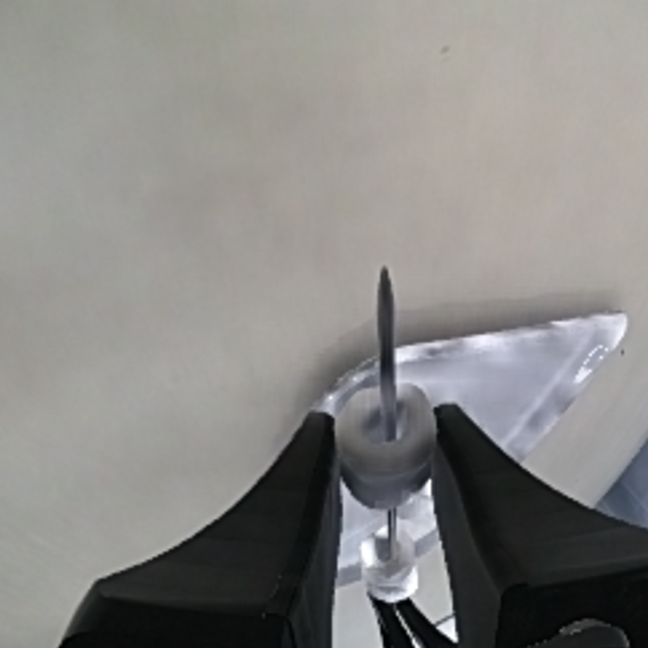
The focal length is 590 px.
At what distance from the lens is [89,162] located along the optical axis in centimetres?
11.4

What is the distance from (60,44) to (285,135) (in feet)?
0.182

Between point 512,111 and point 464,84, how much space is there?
23 mm

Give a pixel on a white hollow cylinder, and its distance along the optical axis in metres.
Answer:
(400, 459), 0.098 metres

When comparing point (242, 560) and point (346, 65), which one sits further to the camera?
point (346, 65)

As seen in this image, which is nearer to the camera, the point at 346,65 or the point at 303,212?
the point at 346,65

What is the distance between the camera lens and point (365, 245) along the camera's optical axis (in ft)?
0.553

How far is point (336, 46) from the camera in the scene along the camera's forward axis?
11.8 cm

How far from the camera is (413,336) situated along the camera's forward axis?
216 millimetres

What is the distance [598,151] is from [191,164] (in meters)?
0.144

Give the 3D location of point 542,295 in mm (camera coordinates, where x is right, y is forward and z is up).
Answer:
(93, 241, 10)

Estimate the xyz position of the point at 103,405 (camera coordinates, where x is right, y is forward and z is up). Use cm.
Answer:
(-6.7, 17.1, -2.6)

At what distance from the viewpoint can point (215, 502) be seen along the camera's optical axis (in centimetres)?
24.5

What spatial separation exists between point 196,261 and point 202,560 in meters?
0.094

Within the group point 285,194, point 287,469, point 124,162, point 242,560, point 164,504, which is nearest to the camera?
point 242,560

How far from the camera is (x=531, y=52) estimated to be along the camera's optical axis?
0.141 m

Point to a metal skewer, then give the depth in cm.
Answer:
[384,330], 8.1 cm

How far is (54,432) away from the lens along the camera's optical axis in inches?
6.71

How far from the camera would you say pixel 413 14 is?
119 millimetres
